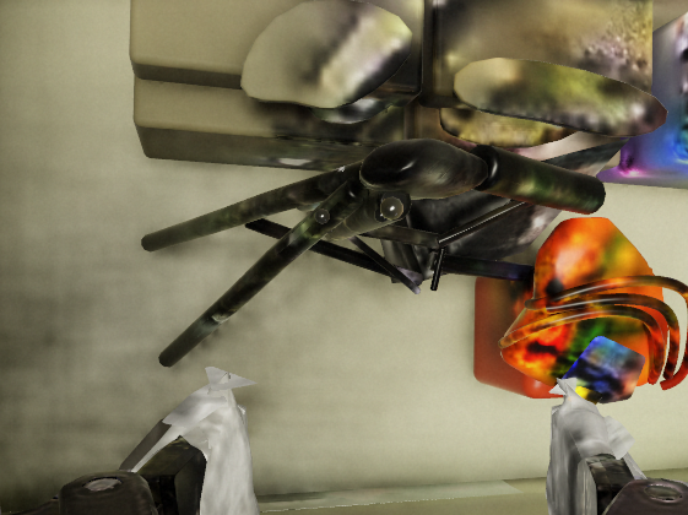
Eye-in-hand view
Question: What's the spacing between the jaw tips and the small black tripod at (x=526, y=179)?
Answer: Measured at the fingertips, my distance to the small black tripod at (x=526, y=179) is 12.6 centimeters.

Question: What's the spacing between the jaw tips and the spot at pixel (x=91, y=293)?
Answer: Measured at the fingertips, my distance to the spot at pixel (x=91, y=293) is 29.5 centimeters.

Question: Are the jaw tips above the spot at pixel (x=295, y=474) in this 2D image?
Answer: Yes.

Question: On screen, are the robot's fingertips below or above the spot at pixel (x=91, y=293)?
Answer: The robot's fingertips appear below the spot at pixel (x=91, y=293) in the photo.

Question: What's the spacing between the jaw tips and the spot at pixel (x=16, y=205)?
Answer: Measured at the fingertips, my distance to the spot at pixel (x=16, y=205) is 31.7 centimeters.

